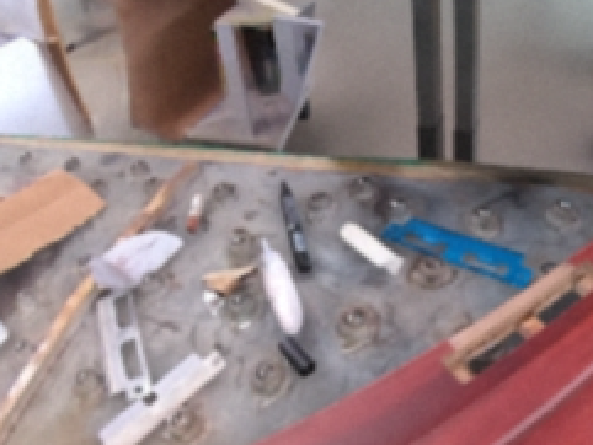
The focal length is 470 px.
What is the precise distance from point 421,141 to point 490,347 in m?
0.90

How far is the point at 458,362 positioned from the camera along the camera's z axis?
28.4 cm

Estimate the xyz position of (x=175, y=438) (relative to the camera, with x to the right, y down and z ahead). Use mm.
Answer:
(-95, 156, 313)

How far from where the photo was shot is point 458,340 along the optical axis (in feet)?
0.94

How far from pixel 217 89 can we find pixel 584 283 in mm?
1969

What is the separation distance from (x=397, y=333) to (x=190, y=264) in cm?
21.7

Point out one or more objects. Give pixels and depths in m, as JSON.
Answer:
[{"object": "whitish metal strip", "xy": [195, 374], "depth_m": 0.342}, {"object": "long red frame board", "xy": [461, 443], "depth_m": 0.222}, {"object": "blue strike plate", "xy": [434, 237], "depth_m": 0.412}, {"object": "creased whitish sheet", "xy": [134, 256], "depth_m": 0.464}, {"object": "white glue bottle", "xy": [289, 298], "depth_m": 0.345}]

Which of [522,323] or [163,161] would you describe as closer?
[522,323]

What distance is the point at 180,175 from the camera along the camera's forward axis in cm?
56.0

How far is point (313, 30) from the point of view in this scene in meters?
1.52

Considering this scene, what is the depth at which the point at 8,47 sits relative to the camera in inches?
59.81

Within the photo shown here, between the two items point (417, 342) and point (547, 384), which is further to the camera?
point (417, 342)

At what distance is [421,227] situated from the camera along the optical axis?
42.6cm

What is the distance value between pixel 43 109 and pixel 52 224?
4.683 feet

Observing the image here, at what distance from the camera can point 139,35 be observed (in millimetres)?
1972

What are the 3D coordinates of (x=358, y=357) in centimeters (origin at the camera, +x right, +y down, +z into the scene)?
(4.3, 10.2, 33.9)

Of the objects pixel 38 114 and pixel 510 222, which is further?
pixel 38 114

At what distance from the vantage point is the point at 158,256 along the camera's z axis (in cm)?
46.4
